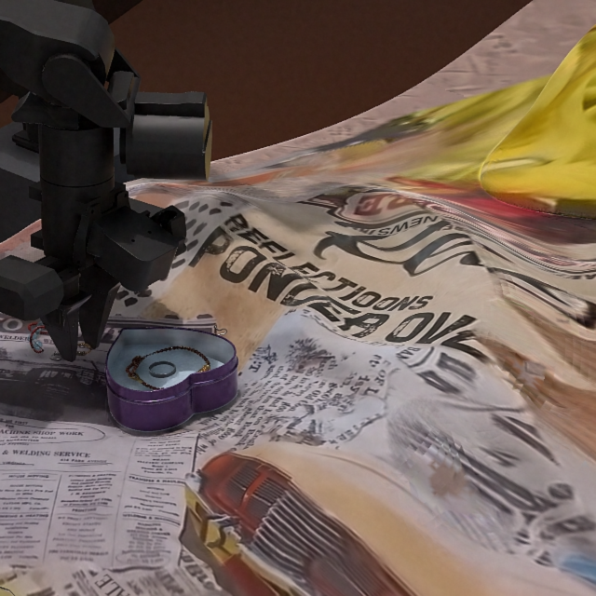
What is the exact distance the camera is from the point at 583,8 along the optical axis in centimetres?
246.6

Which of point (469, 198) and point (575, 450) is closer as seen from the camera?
point (575, 450)

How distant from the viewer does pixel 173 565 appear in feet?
4.971

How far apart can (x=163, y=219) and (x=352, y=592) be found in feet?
1.163

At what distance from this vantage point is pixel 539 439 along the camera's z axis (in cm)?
159.9

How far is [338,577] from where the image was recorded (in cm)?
151.0

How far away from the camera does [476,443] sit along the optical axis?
5.252 ft

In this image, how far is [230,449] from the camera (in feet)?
5.380

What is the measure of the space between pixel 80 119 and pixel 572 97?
693 mm

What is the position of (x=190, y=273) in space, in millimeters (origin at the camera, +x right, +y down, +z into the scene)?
(-90, -21, 1827)

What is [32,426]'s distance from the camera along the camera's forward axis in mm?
1677

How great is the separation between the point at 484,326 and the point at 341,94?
1.929 m

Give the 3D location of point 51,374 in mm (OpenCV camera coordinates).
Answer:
(-195, 61, 1730)

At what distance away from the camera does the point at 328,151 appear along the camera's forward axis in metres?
2.107

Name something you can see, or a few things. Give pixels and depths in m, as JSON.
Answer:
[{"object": "purple heart-shaped box", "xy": [222, 389], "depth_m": 1.690}]

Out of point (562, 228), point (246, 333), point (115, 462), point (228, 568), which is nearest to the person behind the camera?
point (228, 568)

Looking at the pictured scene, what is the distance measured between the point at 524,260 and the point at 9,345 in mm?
435

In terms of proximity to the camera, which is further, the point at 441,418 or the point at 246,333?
the point at 246,333
